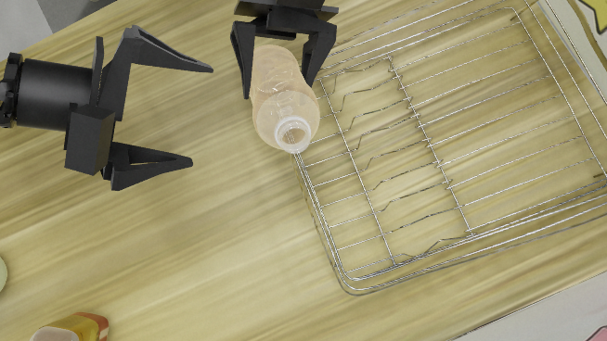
camera range to the orange drink bottle seen at (296, 107): 463 mm
measured depth of the spot at (504, 115): 796 mm
camera range to the spot at (531, 294): 770 mm
3D dist the spot at (504, 115) to the orange drink bottle seen at (296, 107): 441 mm
the spot at (14, 180) camera depth: 747 mm
